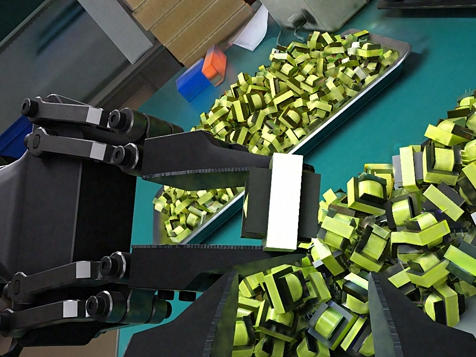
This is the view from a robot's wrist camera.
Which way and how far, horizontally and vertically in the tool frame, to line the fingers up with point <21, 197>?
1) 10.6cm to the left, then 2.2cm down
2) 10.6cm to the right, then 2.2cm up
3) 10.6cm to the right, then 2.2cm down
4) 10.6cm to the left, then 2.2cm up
1) 10.6cm to the left, then 2.2cm down
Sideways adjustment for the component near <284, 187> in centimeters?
0.5cm to the left
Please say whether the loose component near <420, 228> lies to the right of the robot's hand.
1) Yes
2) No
1) Yes
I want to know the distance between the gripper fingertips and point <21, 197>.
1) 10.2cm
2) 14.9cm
2) 14.9cm
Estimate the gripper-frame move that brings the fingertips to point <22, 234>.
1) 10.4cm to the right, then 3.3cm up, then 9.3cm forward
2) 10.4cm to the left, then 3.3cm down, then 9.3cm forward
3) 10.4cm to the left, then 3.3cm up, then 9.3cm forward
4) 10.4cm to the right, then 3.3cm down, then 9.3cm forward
2) 10.4cm to the left, then 3.3cm down, then 9.3cm forward
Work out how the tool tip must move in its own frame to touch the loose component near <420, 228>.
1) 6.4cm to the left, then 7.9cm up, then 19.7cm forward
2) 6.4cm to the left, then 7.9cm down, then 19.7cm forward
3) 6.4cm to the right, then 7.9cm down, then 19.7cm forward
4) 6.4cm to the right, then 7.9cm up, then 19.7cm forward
3) 6.4cm to the right, then 7.9cm down, then 19.7cm forward
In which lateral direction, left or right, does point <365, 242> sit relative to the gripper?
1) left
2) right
2) right
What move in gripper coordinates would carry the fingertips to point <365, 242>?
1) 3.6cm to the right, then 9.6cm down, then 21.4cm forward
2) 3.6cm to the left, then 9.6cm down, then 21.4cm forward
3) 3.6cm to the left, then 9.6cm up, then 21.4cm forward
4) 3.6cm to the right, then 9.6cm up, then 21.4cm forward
1) 3.6cm to the right, then 9.6cm down, then 21.4cm forward
